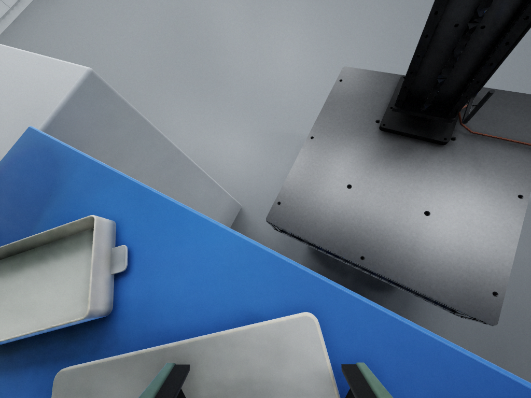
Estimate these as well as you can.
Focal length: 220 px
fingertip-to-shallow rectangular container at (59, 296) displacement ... 20 cm to the left, then 1 cm up, then 9 cm forward
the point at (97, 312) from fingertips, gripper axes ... 14 cm to the left, then 1 cm up, then 6 cm forward
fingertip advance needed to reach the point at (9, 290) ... 10 cm
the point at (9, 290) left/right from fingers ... 26 cm to the left
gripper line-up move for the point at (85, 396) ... 11 cm to the left, then 3 cm down
